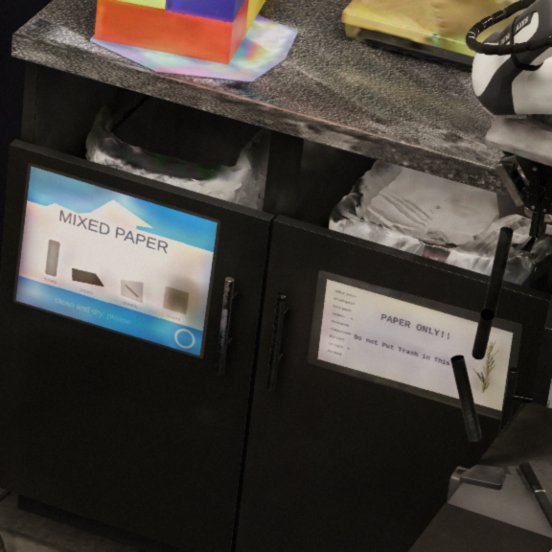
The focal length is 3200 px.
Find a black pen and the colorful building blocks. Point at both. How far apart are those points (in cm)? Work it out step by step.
Black pen: at (540, 498), depth ≈ 368.0 cm
Colorful building blocks: at (219, 45), depth ≈ 435.3 cm
Offset in the image plane ≈ 66.2 cm
Depth offset = 435.3 − 368.0 = 67.3 cm
Distance = √(offset in the image plane² + depth offset²) = √(66.2² + 67.3²) = 94.4 cm
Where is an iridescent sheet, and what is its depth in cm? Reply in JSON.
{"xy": [261, 40], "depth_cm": 443.5}
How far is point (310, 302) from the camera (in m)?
4.403
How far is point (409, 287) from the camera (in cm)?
432.2
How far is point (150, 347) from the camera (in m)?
4.560
